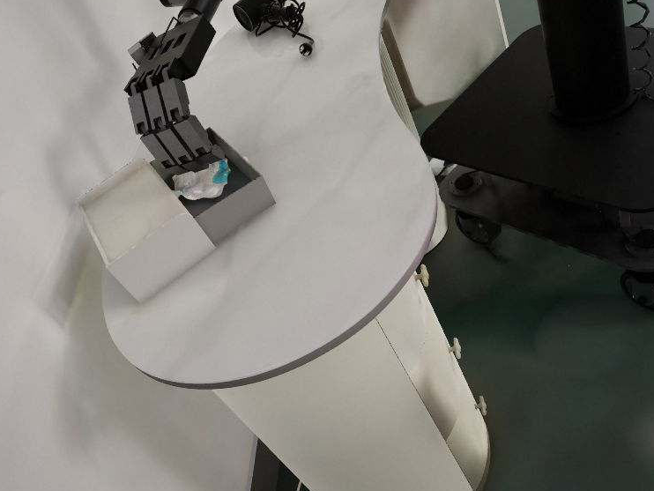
I want to know how far the spot at (x=598, y=91) is from the camera. Reply in plain English. Maybe 1.32 m.
Depth to the black hair dryer at (x=272, y=4), please. Reply in plain English. Somewhere near 1.40 m.
does the spot at (x=553, y=40) sit closer to the lens than the white box at (x=182, y=229) does
Answer yes or no. no
what is distance of the spot at (x=528, y=211) to the camera
Reply in plain English. About 1.50 m from the camera.
What's the camera depth reading for the spot at (x=568, y=26)? Reply in plain English. Looks like 1.23 m.
In terms of distance from the camera, does the spot at (x=459, y=190) exceed the spot at (x=636, y=126)? Answer yes or no. yes
